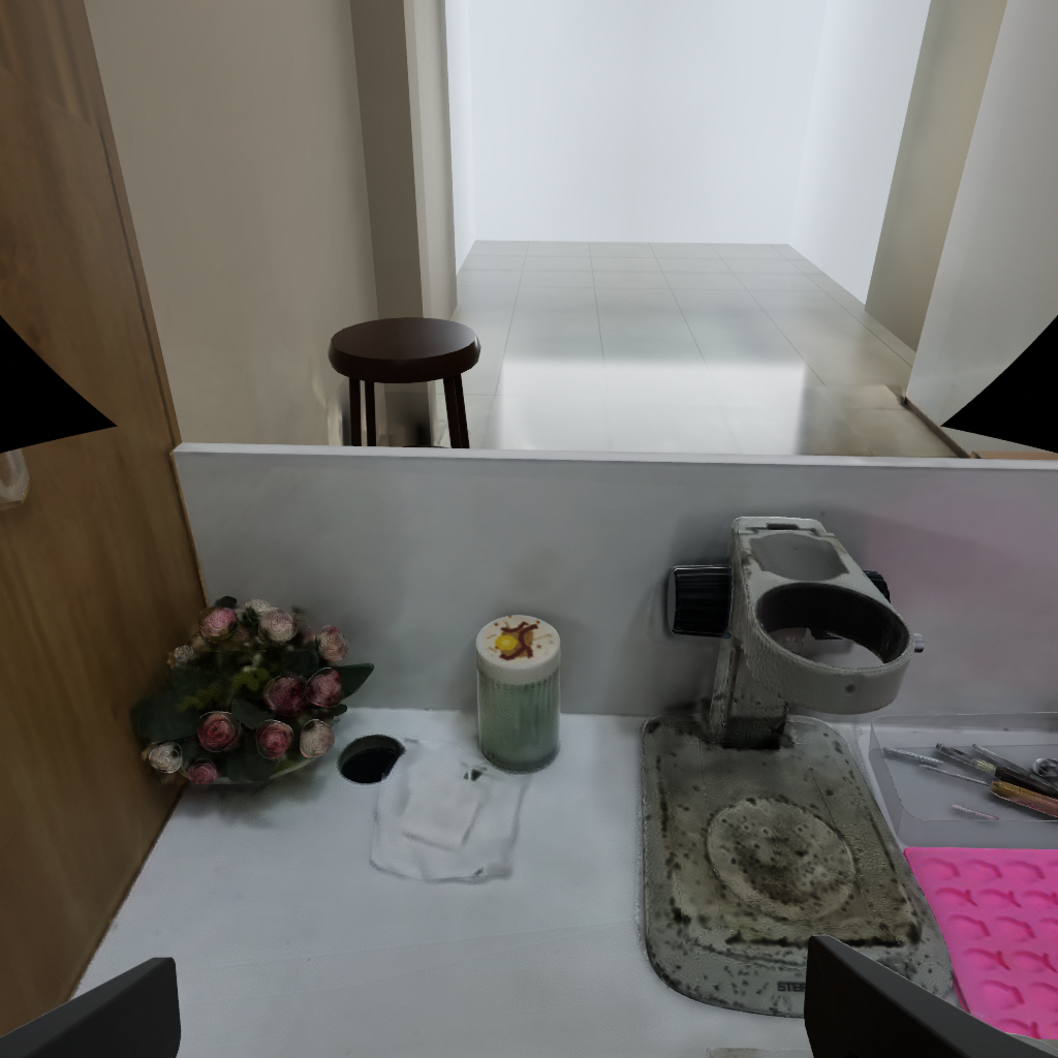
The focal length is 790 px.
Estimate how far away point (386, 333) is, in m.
1.611
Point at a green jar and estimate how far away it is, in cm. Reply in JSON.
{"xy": [507, 688], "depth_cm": 59.1}
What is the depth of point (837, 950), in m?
0.104
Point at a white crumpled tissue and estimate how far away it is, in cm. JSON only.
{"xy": [424, 805], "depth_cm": 59.3}
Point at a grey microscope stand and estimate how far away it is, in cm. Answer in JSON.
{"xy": [775, 840], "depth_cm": 55.6}
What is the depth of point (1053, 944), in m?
0.503
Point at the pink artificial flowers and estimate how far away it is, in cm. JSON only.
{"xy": [230, 715], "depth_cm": 55.9}
